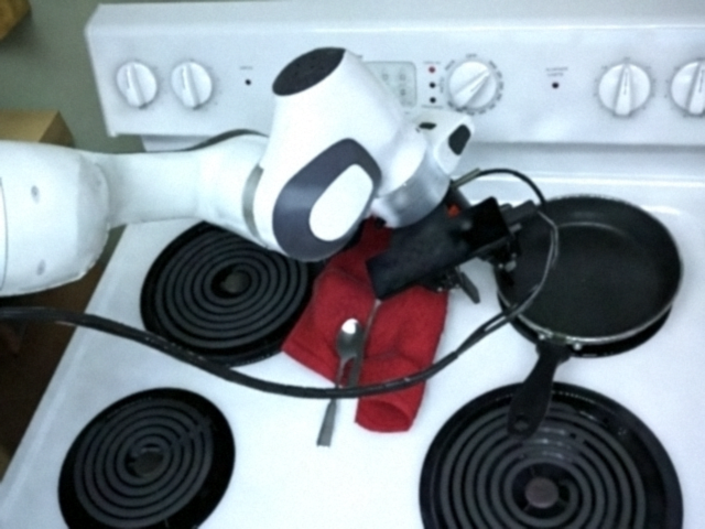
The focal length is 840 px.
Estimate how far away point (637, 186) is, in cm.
102.7
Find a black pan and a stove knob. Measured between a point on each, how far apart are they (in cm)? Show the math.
Black pan: pixel (608, 235), depth ≈ 97.9 cm
Stove knob: pixel (129, 82), depth ≈ 100.3 cm
Offset in the image plane ≈ 59.5 cm
Depth offset = 100.3 − 97.9 = 2.4 cm
Total distance = √(offset in the image plane² + depth offset²) = √(59.5² + 2.4²) = 59.5 cm
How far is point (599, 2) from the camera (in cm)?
88.6
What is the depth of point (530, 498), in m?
0.798
